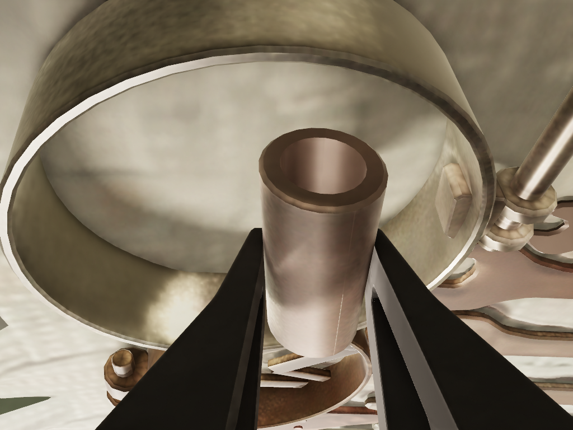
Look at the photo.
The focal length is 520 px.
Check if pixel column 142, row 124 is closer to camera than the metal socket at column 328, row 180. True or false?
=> False.
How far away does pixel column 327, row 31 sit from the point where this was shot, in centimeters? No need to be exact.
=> 10 cm.
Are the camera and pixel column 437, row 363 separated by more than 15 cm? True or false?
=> False.
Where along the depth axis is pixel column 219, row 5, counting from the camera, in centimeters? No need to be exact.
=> 11 cm.
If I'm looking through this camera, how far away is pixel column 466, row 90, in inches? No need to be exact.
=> 6 in.
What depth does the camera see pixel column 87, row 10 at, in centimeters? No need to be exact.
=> 12 cm.
